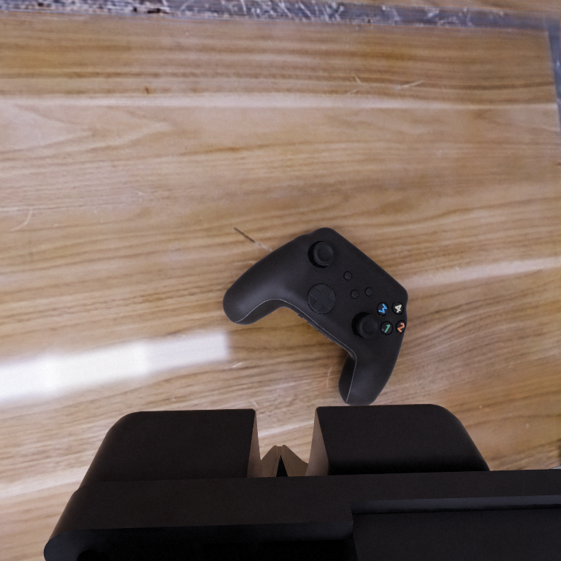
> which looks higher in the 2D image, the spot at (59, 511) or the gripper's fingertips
The gripper's fingertips are higher in the 2D image.
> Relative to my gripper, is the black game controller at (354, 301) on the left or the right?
Should be right.
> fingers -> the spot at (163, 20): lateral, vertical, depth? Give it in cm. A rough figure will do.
9 centimeters to the left, 20 centimeters up and 25 centimeters forward.
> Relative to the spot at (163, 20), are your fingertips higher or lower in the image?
In the image, the fingertips appear lower than the spot at (163, 20).
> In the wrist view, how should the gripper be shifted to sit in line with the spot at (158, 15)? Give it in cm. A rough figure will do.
I'd say 9 centimeters to the left and 20 centimeters up.
